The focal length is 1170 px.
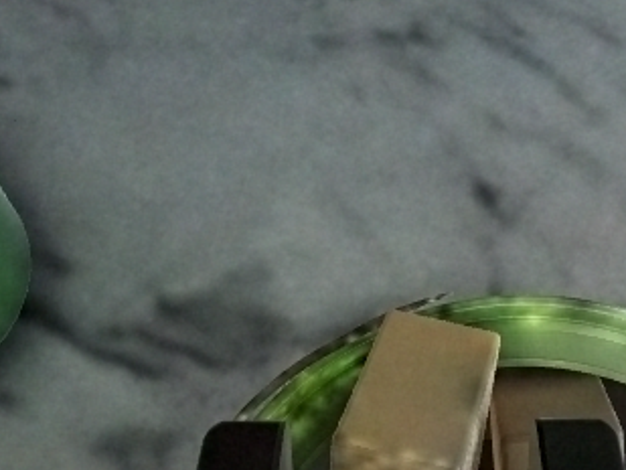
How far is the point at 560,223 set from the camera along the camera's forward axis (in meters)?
0.226

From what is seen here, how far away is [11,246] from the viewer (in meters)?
0.218

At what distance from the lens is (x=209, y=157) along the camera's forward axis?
9.44 inches

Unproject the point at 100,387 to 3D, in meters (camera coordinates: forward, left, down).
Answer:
(0.220, 0.039, 0.028)

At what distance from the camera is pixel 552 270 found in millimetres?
221

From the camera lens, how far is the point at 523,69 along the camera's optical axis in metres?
0.242

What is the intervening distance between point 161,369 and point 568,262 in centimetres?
8.0

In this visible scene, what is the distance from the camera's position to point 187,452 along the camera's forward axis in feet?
0.697

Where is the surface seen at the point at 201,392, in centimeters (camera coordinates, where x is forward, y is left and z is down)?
(21.7, 2.0, 2.9)

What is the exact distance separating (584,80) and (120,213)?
0.098m

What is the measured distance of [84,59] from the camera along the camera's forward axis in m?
0.253

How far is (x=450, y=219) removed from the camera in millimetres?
228

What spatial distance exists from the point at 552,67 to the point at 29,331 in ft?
0.383

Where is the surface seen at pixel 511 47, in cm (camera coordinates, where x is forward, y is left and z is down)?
(24.5, -4.2, -3.9)

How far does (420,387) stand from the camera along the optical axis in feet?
0.440
